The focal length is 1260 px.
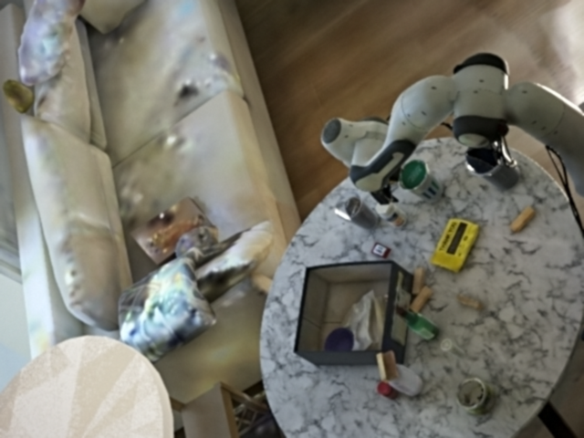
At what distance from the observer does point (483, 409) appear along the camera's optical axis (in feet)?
10.448

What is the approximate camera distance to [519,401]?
3168mm

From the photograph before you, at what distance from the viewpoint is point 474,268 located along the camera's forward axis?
341.5 cm

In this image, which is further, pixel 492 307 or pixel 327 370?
pixel 327 370

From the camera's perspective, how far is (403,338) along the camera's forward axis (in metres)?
3.435

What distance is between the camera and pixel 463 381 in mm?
3217

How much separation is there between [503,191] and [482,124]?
0.750 m

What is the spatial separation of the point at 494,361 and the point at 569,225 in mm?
408

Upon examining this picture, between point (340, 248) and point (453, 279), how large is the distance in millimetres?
416

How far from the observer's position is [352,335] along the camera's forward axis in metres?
3.517

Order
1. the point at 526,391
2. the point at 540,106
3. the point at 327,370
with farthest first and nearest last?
1. the point at 327,370
2. the point at 526,391
3. the point at 540,106

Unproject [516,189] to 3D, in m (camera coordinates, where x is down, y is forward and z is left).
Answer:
(-0.081, 3.443, -0.614)

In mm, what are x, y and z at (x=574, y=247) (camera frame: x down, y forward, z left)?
(74, 3261, -731)

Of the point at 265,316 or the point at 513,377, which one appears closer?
the point at 513,377

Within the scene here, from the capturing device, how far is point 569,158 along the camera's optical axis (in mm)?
2858

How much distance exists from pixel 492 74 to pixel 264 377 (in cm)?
130.5

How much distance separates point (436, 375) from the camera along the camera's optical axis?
131.67 inches
